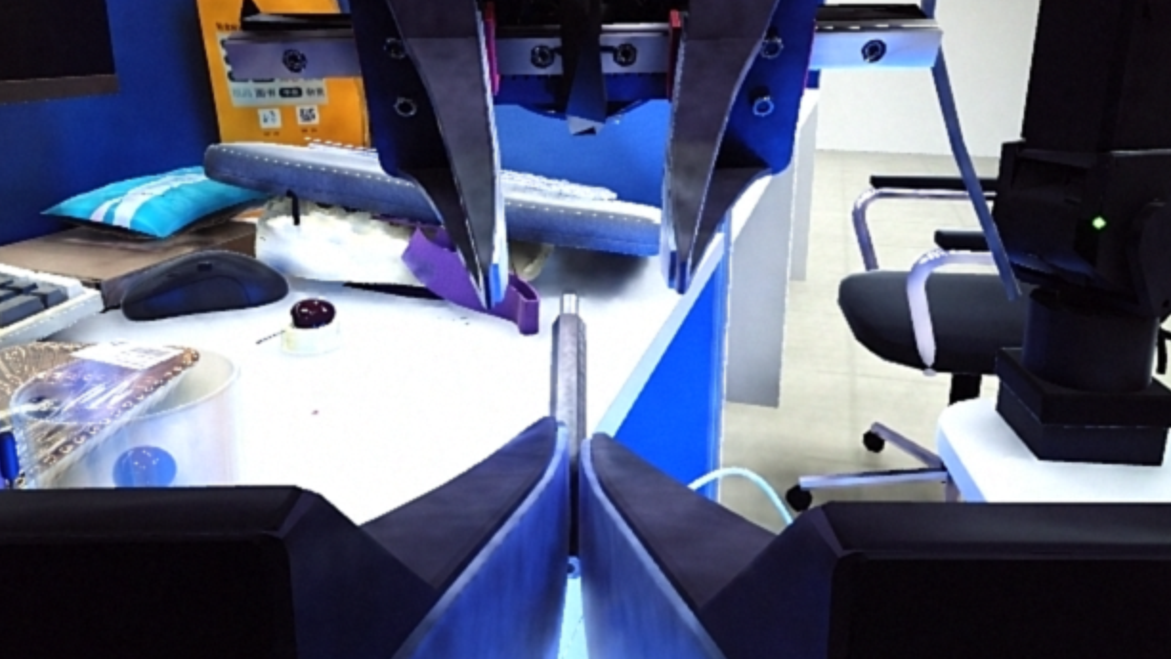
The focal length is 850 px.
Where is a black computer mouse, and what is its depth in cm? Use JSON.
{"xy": [176, 295], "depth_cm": 65.7}
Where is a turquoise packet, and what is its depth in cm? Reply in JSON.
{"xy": [157, 216], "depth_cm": 75.5}
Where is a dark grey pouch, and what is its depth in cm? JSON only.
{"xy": [314, 176], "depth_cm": 70.9}
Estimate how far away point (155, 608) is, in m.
0.035
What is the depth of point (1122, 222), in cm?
39.3
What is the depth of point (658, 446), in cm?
103.7
